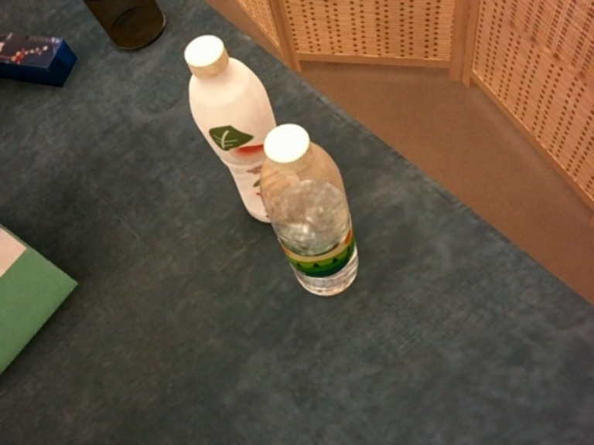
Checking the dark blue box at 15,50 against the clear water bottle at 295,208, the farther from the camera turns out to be the dark blue box.
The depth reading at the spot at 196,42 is 42.7 cm.
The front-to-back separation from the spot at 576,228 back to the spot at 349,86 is 30.7 cm.
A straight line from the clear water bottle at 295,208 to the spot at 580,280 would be 108.0 cm long.
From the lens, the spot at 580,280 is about 125.7 cm away.
